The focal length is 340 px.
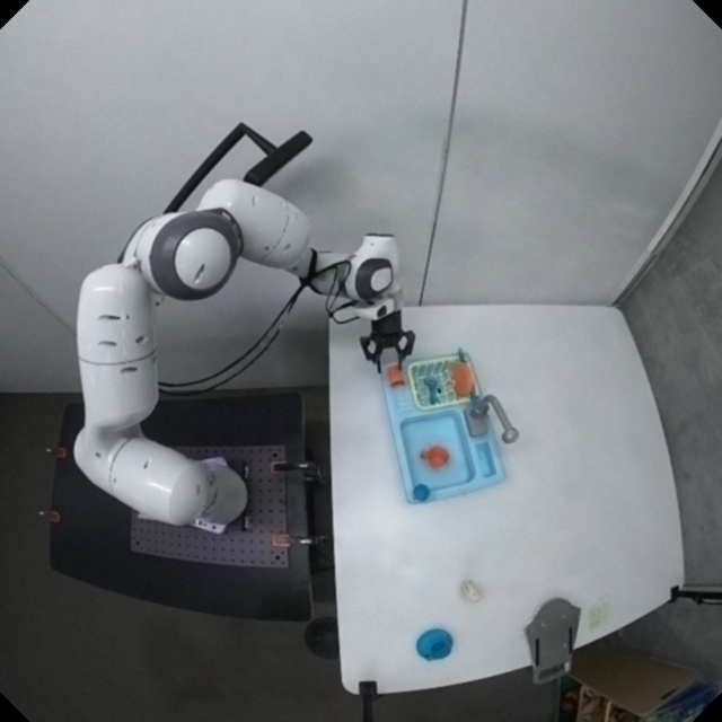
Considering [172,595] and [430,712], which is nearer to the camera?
[172,595]

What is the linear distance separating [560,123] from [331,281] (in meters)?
0.638

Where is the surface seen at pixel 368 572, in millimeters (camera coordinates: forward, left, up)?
(766, -19, -555)

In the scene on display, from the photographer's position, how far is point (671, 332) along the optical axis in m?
0.852

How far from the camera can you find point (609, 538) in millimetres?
748

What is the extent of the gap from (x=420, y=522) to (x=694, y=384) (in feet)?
3.411

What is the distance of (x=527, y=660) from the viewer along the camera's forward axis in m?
0.602

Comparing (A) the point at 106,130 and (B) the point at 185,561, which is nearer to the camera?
(A) the point at 106,130

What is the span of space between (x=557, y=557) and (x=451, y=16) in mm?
1301

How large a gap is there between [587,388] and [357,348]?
2.671ft

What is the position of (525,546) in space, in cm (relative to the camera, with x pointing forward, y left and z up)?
(77.3, -46.2, -52.2)

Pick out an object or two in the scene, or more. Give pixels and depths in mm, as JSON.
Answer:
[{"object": "grey plate", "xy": [556, 623], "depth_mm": 633}, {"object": "grey toy faucet", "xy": [474, 424], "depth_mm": 833}, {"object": "yellow dish drying rack", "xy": [442, 359], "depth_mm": 931}]

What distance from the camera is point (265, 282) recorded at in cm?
100.0

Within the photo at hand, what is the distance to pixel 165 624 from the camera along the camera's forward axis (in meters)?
1.127

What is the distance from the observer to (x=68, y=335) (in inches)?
44.94

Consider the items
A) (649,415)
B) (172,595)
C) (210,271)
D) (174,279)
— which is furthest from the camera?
(649,415)

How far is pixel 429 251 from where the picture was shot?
2.993ft

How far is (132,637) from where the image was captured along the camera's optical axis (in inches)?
41.64
